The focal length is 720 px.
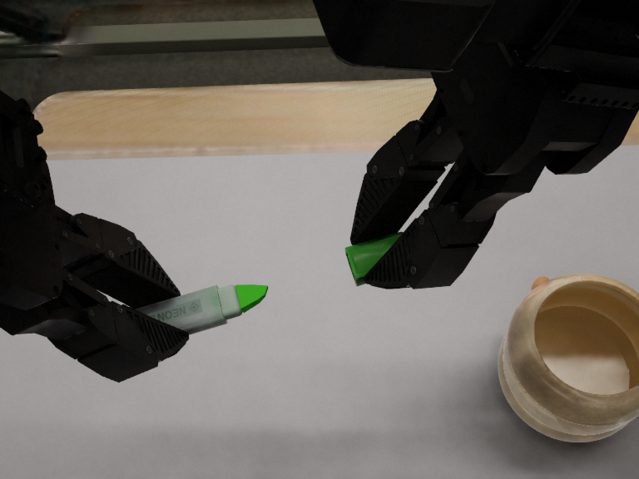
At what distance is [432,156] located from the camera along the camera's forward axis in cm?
37.5

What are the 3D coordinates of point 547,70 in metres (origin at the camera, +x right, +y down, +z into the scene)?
(0.087, -0.065, 0.275)

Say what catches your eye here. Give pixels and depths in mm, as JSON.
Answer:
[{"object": "beige ribbed container", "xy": [594, 360], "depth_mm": 563}, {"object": "highlighter pen", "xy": [211, 313], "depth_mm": 426}]

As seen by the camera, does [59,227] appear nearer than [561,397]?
Yes

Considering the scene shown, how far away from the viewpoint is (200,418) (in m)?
0.579

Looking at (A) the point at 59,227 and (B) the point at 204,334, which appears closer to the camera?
(A) the point at 59,227

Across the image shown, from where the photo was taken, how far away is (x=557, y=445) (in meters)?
0.543

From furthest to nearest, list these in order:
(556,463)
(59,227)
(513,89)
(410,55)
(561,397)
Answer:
(556,463) → (561,397) → (59,227) → (513,89) → (410,55)

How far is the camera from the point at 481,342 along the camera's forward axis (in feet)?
1.914

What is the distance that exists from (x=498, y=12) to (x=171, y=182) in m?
0.492

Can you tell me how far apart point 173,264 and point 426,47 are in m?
0.454

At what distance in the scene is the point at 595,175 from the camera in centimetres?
63.9

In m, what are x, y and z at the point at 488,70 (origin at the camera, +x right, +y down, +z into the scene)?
(0.070, -0.070, 0.300)

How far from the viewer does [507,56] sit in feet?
0.952

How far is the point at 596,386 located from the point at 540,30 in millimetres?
386

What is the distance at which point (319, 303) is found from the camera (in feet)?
2.009

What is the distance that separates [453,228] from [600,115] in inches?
3.48

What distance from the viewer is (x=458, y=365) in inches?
22.71
